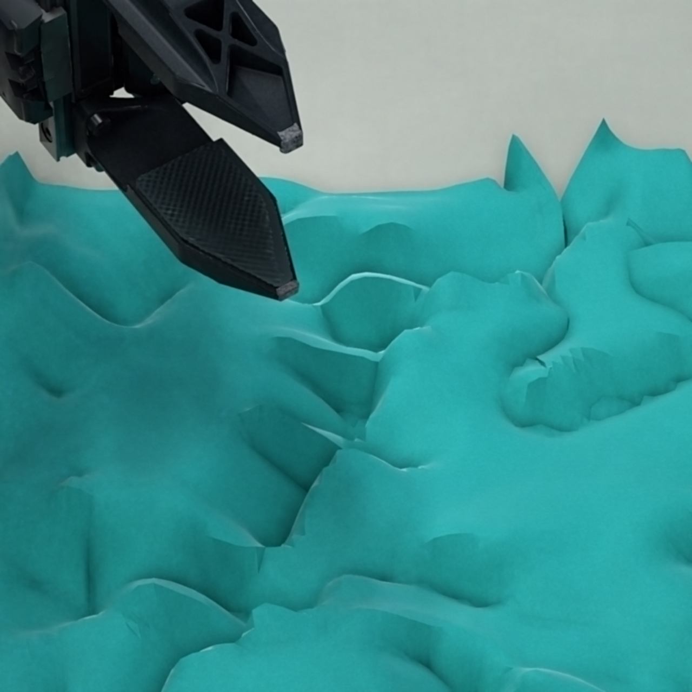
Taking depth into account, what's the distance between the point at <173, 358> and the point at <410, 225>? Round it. ~9 centimetres
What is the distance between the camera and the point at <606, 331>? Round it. ~76 centimetres
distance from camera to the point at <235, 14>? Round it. ~58 centimetres
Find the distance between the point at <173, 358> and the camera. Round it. ~75 centimetres
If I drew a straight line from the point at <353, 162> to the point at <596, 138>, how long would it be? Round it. ~8 centimetres
